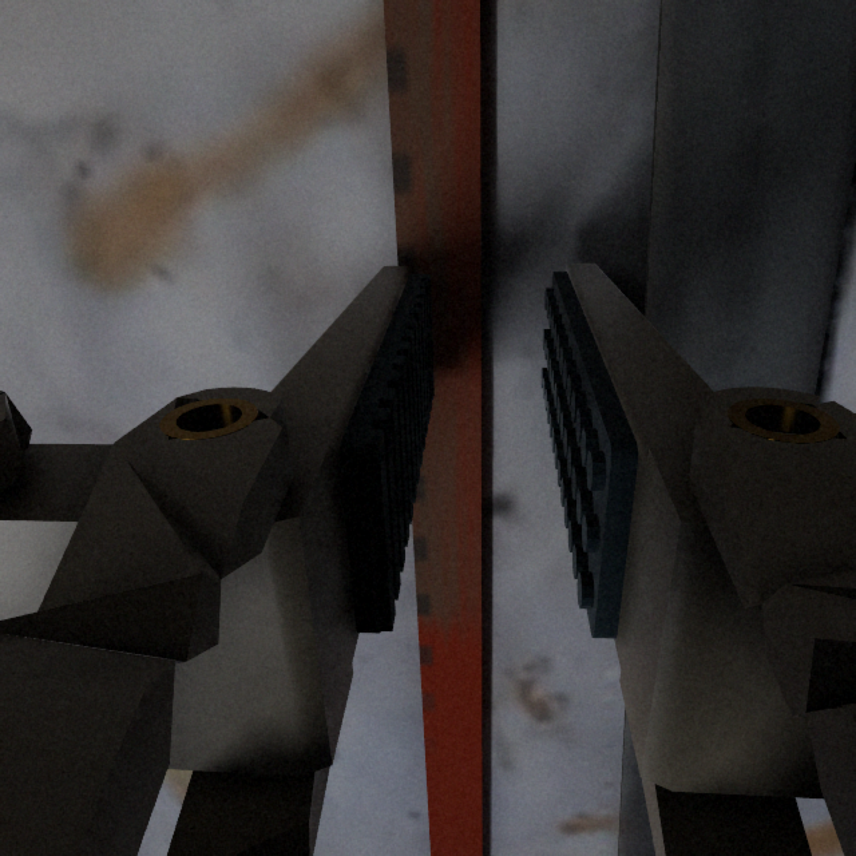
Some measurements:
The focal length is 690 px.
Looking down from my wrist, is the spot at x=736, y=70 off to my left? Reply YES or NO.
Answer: NO
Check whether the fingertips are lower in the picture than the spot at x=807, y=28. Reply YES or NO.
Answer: YES
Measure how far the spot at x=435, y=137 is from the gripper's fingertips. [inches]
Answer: 1
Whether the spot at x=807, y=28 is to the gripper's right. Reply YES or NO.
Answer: YES
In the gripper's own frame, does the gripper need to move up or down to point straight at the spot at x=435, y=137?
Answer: up
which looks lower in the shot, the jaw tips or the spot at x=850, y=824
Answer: the spot at x=850, y=824
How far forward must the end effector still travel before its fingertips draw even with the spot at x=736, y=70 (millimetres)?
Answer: 6
